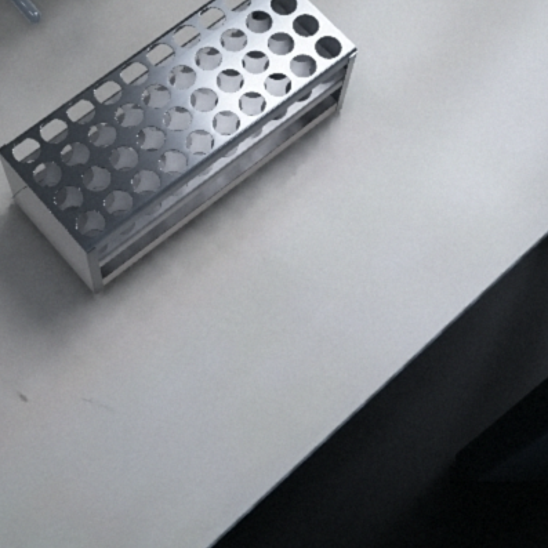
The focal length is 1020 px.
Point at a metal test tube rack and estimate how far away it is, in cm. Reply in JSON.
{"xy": [203, 158], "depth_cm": 76.3}
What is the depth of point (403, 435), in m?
1.530
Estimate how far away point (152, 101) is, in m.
0.818
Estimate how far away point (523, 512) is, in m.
1.492
